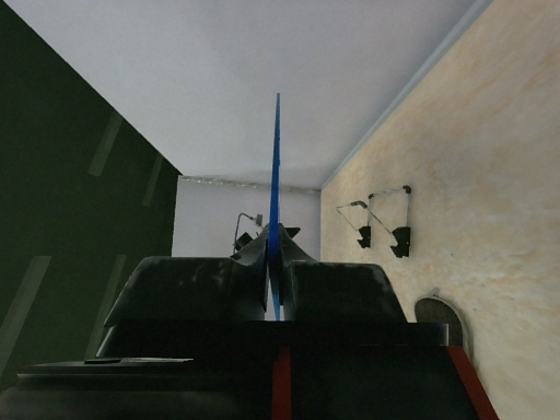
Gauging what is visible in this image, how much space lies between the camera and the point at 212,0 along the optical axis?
1.037 feet

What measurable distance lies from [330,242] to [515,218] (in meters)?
0.653

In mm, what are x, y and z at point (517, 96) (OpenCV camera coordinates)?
(333, -158, 229)

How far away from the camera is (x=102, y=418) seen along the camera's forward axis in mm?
26

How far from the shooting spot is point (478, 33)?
11.15 inches

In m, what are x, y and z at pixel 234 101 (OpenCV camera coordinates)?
(-0.145, -0.347, 0.523)

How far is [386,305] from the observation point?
0.101 ft

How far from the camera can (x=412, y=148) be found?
397 millimetres

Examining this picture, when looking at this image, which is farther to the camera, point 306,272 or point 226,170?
point 226,170

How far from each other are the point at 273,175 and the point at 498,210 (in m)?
0.344

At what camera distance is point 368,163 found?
1.906ft

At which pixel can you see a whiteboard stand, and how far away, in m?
(400, 234), 0.377 m

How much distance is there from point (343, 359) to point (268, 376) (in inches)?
0.55

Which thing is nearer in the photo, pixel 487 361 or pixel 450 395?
pixel 450 395

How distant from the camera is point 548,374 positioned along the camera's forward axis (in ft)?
0.609

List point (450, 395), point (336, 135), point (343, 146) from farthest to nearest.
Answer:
point (343, 146) > point (336, 135) > point (450, 395)

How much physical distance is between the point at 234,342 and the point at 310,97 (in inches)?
23.50

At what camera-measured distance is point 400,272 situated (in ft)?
1.308
